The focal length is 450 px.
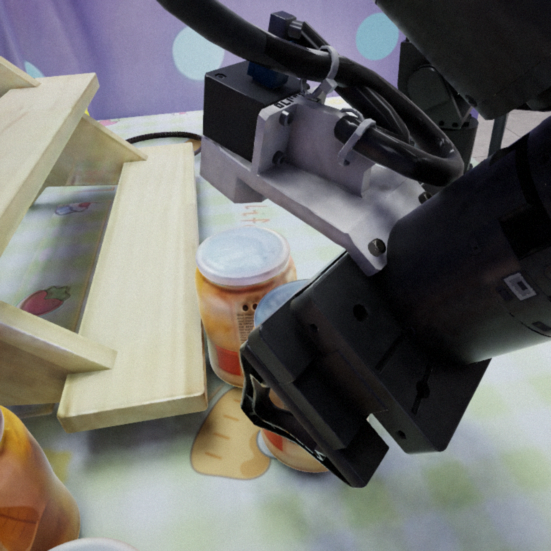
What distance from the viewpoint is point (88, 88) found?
0.44 meters

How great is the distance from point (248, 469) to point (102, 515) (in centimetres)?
7.9

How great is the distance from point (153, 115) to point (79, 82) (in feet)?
1.15

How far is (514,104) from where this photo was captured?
92mm

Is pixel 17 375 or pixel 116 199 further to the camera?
pixel 116 199

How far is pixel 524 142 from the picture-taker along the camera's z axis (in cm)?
12.9

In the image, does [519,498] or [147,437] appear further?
[147,437]

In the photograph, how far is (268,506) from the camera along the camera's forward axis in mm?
234

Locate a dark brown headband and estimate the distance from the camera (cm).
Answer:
(143, 138), 68.7 cm

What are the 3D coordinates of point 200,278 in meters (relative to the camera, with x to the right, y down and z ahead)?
(-0.044, 0.001, 0.262)

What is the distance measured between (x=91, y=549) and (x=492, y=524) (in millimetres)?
188

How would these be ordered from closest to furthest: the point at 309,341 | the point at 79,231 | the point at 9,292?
the point at 309,341
the point at 9,292
the point at 79,231

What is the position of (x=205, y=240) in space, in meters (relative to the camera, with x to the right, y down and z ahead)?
(-0.043, -0.022, 0.277)

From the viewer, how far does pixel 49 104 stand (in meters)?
0.39

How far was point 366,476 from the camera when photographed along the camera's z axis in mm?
150

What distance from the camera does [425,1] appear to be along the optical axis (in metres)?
0.09

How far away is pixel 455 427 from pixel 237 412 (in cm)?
16.8

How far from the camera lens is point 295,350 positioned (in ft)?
0.47
